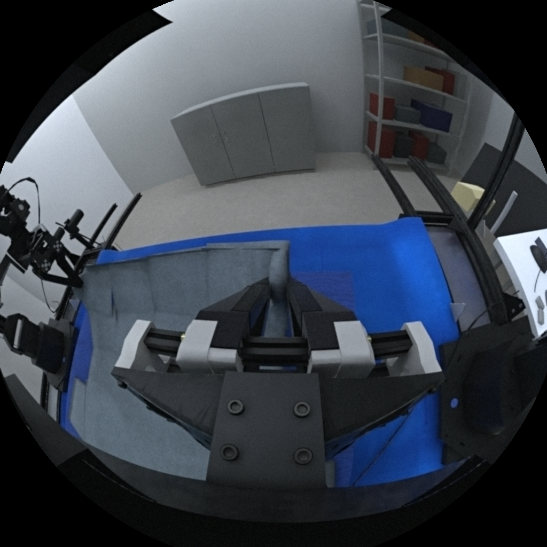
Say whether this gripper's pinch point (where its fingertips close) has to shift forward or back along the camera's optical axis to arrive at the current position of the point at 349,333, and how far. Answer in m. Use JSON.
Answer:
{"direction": "back", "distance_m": 0.086}

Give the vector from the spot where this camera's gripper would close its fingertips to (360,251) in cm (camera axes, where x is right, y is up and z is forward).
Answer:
(14.8, 4.3, 16.9)

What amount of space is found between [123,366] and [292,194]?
5.583ft

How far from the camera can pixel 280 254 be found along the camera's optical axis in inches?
5.90

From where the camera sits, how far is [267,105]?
119.2 centimetres

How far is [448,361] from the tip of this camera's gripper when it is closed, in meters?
0.26

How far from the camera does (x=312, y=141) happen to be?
1456 millimetres

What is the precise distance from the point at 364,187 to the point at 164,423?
1.88m

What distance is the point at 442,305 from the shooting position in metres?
0.23

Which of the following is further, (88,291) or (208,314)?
(88,291)

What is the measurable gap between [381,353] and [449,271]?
0.35 m

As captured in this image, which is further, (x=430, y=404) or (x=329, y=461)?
(x=430, y=404)

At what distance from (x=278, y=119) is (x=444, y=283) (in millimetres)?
1670

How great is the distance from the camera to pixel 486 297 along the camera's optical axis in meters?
0.22

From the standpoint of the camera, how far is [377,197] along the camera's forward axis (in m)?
1.42

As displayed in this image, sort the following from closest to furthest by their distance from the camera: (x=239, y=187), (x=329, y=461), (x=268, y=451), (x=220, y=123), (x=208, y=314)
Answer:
(x=268, y=451) < (x=208, y=314) < (x=329, y=461) < (x=220, y=123) < (x=239, y=187)

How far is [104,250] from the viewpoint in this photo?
0.47m

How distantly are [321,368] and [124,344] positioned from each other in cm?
9.2

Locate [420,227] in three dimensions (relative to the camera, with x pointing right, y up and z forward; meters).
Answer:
(0.282, 0.088, 0.307)

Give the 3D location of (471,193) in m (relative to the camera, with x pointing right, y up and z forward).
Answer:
(0.625, 0.253, 0.371)

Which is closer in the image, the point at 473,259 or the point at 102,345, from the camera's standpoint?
the point at 102,345

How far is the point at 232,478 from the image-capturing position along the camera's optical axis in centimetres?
2.6

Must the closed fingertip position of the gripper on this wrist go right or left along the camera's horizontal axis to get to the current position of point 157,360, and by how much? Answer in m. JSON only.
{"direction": "left", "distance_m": 0.068}

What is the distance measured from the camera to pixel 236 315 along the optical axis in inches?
3.35

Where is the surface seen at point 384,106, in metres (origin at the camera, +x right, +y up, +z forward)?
(0.964, 1.452, 1.121)

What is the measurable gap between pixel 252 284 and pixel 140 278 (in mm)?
183

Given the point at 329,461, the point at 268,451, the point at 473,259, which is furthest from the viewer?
the point at 473,259
